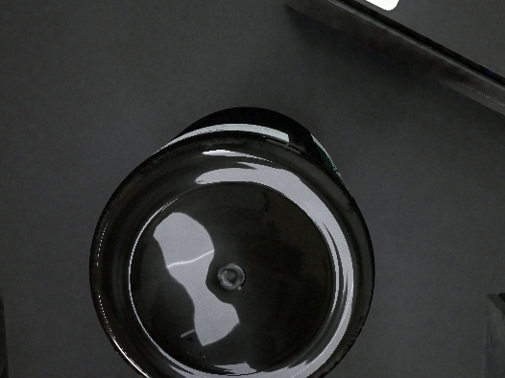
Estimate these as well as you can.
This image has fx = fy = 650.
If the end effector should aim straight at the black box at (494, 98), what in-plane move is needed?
right 7.4 centimetres / up 4.0 centimetres
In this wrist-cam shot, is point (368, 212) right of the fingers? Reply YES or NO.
YES
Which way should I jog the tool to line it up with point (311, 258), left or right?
right
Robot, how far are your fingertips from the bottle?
~1.4 centimetres
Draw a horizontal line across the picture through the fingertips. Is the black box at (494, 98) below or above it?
above
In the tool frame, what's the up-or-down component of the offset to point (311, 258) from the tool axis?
up 0.9 centimetres
